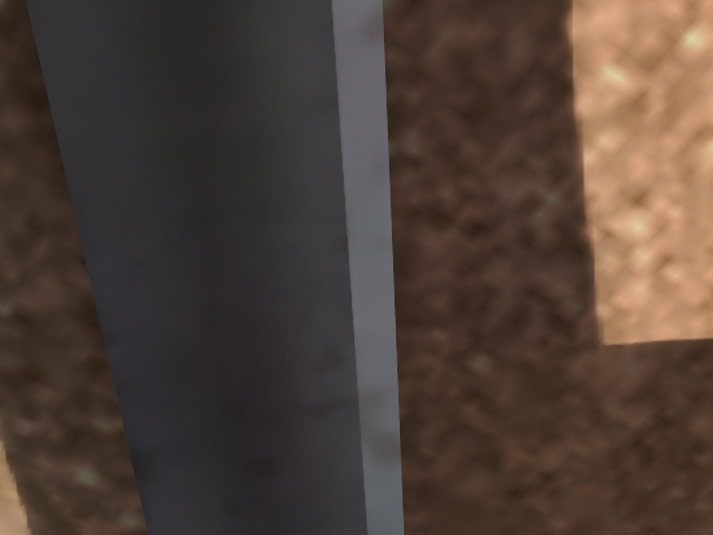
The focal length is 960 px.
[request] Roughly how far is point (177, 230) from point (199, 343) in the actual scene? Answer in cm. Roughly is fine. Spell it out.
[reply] one centimetre
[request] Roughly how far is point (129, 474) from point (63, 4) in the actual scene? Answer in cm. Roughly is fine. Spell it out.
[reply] eight centimetres
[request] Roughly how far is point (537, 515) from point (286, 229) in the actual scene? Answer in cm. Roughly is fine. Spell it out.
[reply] seven centimetres
